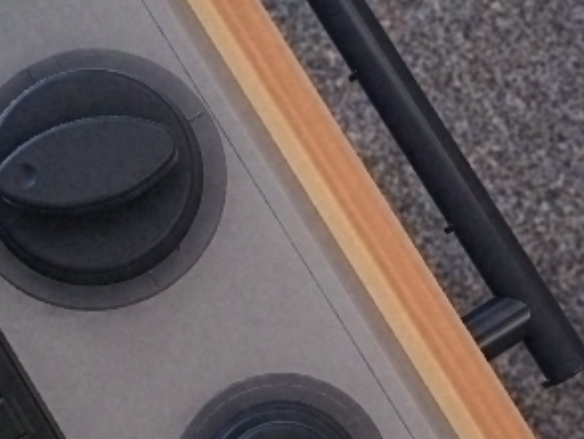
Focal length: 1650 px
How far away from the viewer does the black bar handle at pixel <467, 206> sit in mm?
around 442 millimeters

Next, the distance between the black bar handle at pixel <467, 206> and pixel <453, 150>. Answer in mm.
around 16 millimeters

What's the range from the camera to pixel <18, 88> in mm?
around 372 millimeters

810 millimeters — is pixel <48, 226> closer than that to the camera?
yes

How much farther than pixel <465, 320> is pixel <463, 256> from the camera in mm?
around 482 millimeters

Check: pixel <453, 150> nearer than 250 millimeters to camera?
no

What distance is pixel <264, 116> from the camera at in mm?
around 388 millimeters

